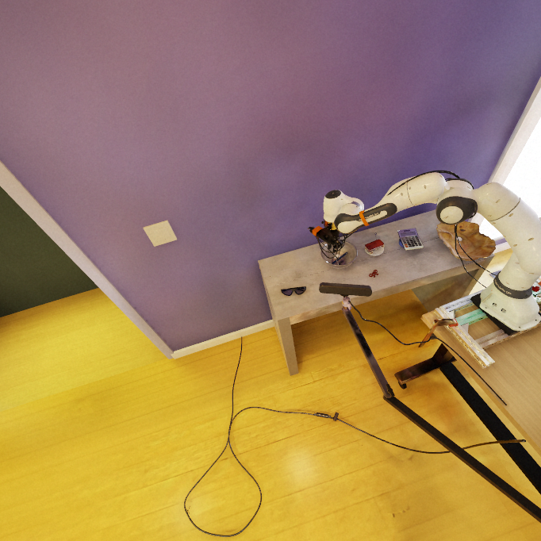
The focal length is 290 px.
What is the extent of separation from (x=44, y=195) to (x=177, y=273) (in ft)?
2.285

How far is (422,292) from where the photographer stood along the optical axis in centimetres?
222.5

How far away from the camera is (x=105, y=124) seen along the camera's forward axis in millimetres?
1051

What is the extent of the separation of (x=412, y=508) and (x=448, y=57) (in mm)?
2147

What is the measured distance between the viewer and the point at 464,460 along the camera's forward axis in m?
0.740

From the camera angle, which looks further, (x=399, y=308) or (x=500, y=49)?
(x=399, y=308)

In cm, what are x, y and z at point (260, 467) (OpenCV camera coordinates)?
(-6.1, 119.3, 170.3)

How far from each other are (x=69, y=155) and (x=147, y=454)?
1.793 m

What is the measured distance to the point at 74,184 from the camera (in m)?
1.160

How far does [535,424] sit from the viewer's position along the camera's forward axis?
101.6 cm

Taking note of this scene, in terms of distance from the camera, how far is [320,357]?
2.108 meters

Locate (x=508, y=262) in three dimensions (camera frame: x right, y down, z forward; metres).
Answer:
(0.926, -0.031, 1.147)

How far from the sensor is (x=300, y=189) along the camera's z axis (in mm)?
1490

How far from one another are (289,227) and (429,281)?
2.656 feet

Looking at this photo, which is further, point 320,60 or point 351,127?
point 351,127

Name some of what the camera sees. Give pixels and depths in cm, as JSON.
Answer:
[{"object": "calculator", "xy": [411, 242], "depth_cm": 164.0}]

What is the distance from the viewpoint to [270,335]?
2280 mm

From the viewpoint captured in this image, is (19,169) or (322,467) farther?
(322,467)
